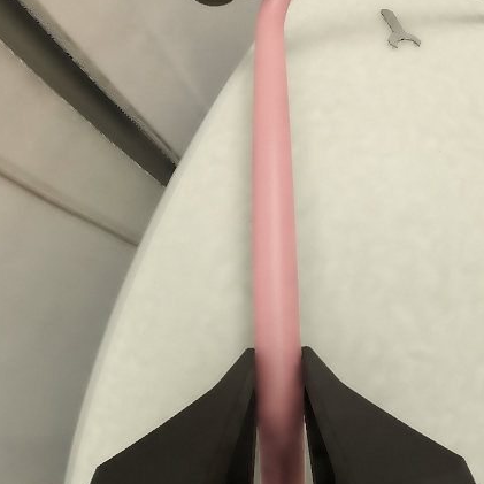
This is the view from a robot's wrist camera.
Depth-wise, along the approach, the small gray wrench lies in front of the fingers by 5.3 inches.
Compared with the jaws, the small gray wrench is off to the right.
